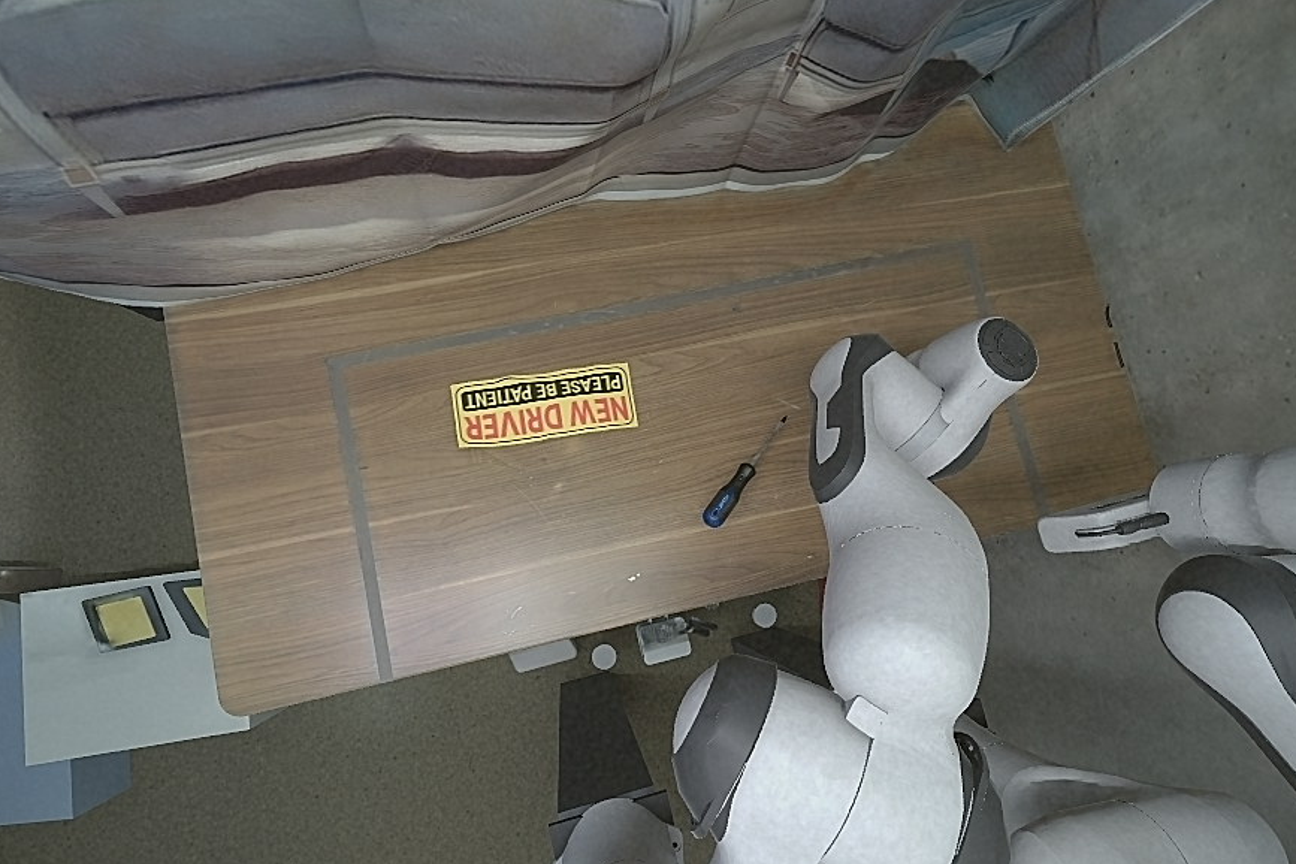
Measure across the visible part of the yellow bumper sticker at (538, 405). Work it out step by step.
Physical size ~ 26.6 cm
Endpoints: (455, 418), (632, 392)
Size in pixels = sqrt((632 - 455)**2 + (418 - 392)**2) = 179 px
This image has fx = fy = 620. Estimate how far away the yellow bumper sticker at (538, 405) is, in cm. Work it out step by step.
Distance from the camera = focal length * physical size / size in pixels = 620 * 26.6 / 179 = 92.1 cm
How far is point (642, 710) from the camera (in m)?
1.74
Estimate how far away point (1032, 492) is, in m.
1.01
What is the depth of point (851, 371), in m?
0.60
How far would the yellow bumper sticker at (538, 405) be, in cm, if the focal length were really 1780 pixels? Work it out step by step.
Distance from the camera = focal length * physical size / size in pixels = 1780 * 26.6 / 179 = 264.5 cm
